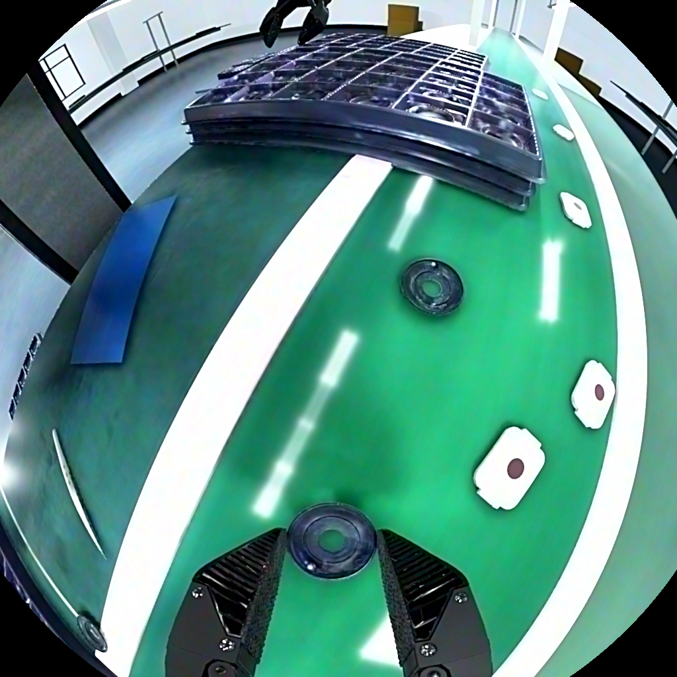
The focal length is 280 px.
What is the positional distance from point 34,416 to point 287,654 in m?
0.322

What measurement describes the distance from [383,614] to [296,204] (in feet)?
1.026

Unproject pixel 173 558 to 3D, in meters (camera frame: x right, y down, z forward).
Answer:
(-0.113, 0.151, 0.128)

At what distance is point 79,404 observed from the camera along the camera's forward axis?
16.9cm

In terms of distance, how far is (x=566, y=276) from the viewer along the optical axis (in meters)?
0.188

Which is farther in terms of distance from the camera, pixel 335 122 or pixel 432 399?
pixel 335 122

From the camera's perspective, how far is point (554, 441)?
14.3 centimetres

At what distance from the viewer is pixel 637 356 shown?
15.1cm

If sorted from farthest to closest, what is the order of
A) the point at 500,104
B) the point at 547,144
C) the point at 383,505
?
the point at 547,144
the point at 500,104
the point at 383,505

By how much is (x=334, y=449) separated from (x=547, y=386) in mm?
151

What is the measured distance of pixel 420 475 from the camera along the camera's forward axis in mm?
146

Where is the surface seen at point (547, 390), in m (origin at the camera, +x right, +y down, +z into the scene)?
(0.145, 0.036, 0.156)

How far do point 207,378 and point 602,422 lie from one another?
11.21 inches

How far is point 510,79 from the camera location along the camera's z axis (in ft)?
1.386

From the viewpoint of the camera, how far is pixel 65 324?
20.2 cm

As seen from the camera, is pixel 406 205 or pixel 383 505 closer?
pixel 383 505

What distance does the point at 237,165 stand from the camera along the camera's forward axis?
10.22 inches
